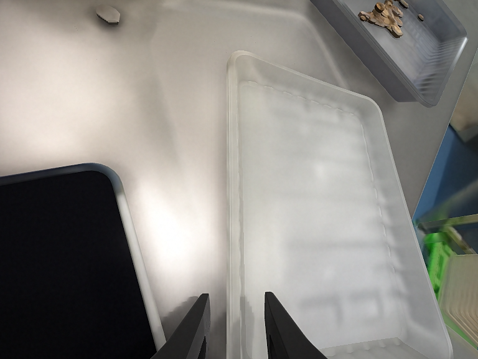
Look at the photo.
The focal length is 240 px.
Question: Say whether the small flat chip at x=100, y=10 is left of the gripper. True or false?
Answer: True.

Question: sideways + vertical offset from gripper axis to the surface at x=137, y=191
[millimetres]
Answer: The sideways and vertical offset from the gripper's axis to the surface at x=137, y=191 is 46 millimetres to the left and 41 millimetres up.

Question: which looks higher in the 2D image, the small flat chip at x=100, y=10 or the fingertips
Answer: The small flat chip at x=100, y=10 is higher in the 2D image.

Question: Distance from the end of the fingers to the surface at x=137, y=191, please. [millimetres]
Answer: The distance separating the surface at x=137, y=191 from the fingertips is 67 millimetres.

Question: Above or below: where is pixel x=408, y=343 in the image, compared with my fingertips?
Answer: In the image, pixel x=408, y=343 is below the fingertips.

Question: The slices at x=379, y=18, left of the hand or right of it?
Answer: For alignment with the slices at x=379, y=18, the direction of travel is right.

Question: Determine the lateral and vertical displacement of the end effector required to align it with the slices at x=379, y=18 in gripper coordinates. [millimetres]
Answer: The in-plane displacement from the gripper axis to the slices at x=379, y=18 amounts to 167 millimetres to the right and 171 millimetres up.

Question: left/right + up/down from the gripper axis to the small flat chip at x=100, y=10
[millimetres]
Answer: To line the gripper up with the small flat chip at x=100, y=10 in its own frame, it should move 74 millimetres to the left and 128 millimetres up.

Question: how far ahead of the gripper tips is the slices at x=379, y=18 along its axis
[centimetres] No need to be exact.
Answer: The axial distance from the jaws to the slices at x=379, y=18 is 24 centimetres.

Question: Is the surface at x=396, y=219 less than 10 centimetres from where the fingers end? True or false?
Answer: False.

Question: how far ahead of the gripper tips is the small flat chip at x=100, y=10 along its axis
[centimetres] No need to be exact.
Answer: In the gripper's forward direction, the gap from the tips to the small flat chip at x=100, y=10 measures 8 centimetres.

